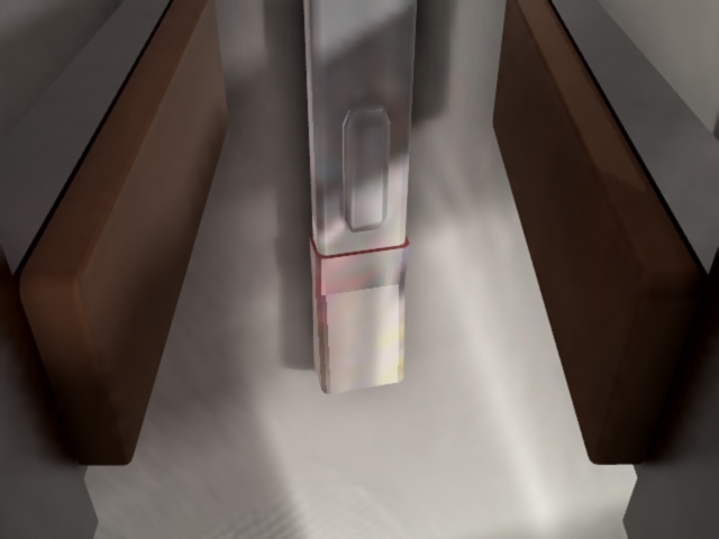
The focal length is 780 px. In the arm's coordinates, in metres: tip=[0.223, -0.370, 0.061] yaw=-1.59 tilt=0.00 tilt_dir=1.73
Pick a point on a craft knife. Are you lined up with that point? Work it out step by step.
Craft knife: at (360, 100)
Spot straight below the gripper: (360, 34)
Error right in the image ≈ 0.000 m
Error up in the image ≈ -0.007 m
Image right, in the arm's axes = (cos(yaw), sin(yaw)) = (cos(-1.59), sin(-1.59)) = (-0.019, -1.000)
Image up, in the arm's axes = (-sin(yaw), cos(yaw)) = (1.000, -0.019)
Move = error right × image right + error up × image up = 0.000 × (-0.019, -1.000) + (-0.007) × (1.000, -0.019) = (-0.007, 0.000) m
New position = tip + move = (0.223, -0.370) + (-0.007, 0.000) = (0.216, -0.370) m
Length of the move = √((-0.007)² + 0.000²) = 0.007 m
Lined up (within 0.02 m)? 0.007 < 0.02, so yes
